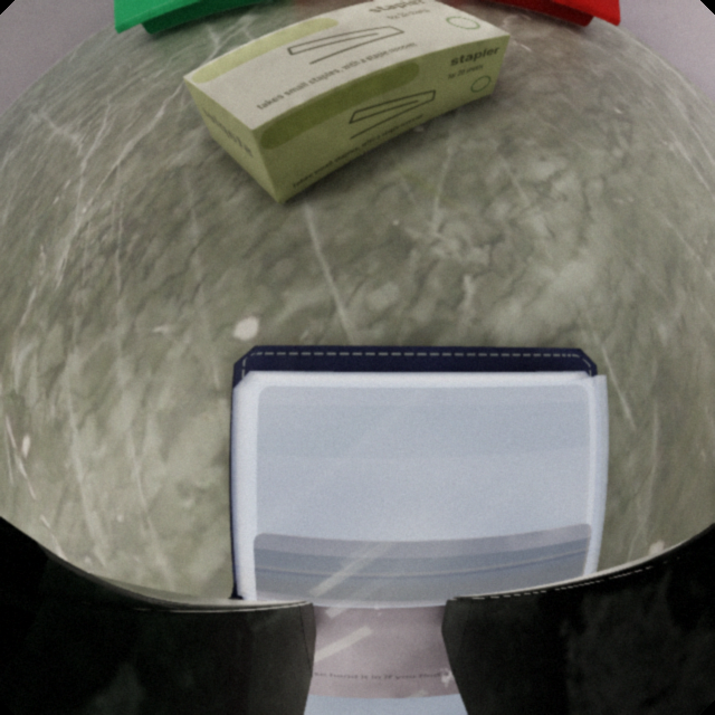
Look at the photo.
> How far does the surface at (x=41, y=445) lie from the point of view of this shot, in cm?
8.9cm.
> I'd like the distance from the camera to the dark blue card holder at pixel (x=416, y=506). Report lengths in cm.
7.0cm.
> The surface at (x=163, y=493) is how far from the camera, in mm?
86mm.
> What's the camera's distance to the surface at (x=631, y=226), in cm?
10.0cm.
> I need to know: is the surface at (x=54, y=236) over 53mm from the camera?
Yep.
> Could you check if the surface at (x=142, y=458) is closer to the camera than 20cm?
Yep.
